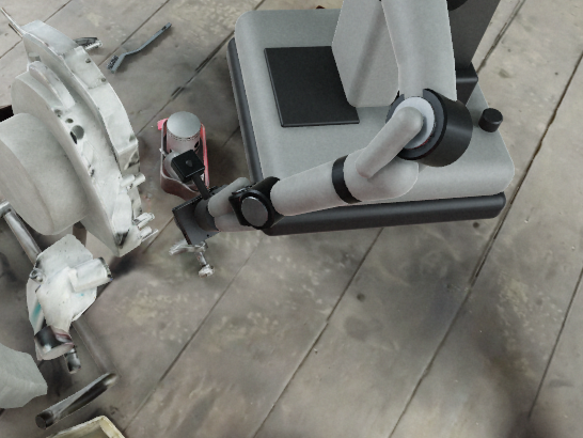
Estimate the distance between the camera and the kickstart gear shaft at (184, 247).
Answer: approx. 1.35m
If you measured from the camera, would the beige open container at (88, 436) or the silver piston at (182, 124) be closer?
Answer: the beige open container
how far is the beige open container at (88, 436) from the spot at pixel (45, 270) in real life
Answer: approx. 0.34m
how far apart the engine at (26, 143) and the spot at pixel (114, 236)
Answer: approx. 0.17m
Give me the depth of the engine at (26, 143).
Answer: approx. 0.96m
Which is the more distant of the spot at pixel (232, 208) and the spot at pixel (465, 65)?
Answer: the spot at pixel (465, 65)
